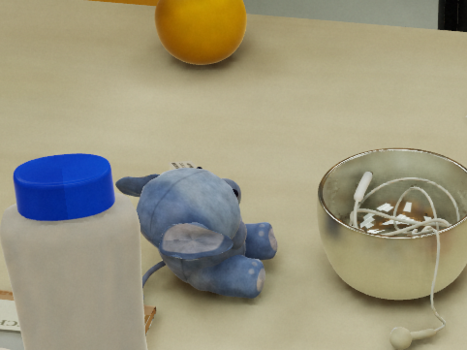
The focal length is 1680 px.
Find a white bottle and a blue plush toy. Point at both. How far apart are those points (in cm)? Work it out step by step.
White bottle: pixel (81, 300), depth ≈ 93.2 cm
Blue plush toy: pixel (167, 206), depth ≈ 109.5 cm
Difference across the image ≈ 7.3 cm
Depth difference = 109.5 - 93.2 = 16.3 cm
Straight-line distance = √(difference across the image² + depth difference²) = √(7.3² + 16.3²) = 17.9 cm
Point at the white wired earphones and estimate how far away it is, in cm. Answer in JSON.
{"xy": [404, 338], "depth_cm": 109.7}
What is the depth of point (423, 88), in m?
1.367
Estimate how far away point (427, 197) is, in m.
1.166
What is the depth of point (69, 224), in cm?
90.4
